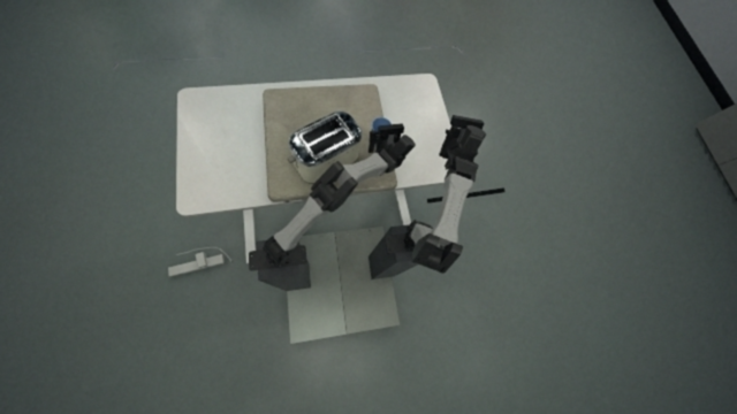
What is the distance between the camera and the white power strip at <179, 269>? (Unit: m) No need to be exact. Leave out the unit.
1.7
dist the white power strip at <179, 269> to the point at <375, 52>? (Unit: m) No need to be exact. Leave out the unit.
2.1
From the camera's viewpoint, is the point at <270, 360> closer in than the point at <375, 52>? True or false?
True
Is the distance from the camera to the point at <96, 158> smaller than the distance from the camera to the point at <174, 412>? True or false?
False
